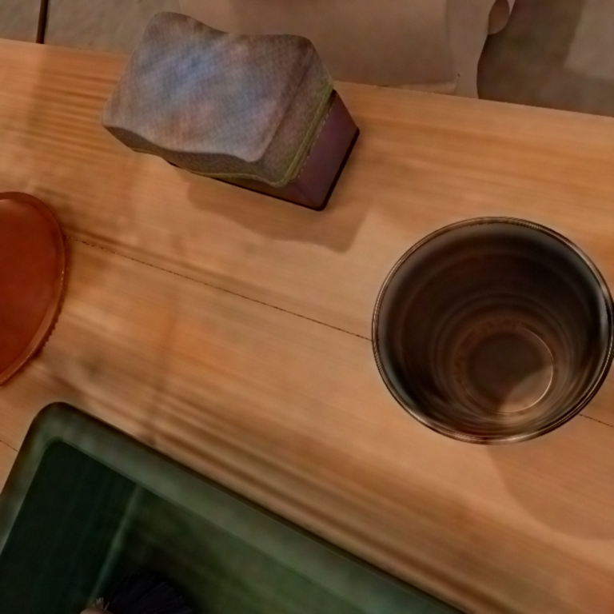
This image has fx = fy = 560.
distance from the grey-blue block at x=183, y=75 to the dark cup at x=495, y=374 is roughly 8.8 in
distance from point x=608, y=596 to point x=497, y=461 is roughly 2.7 in
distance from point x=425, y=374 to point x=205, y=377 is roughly 6.0 in
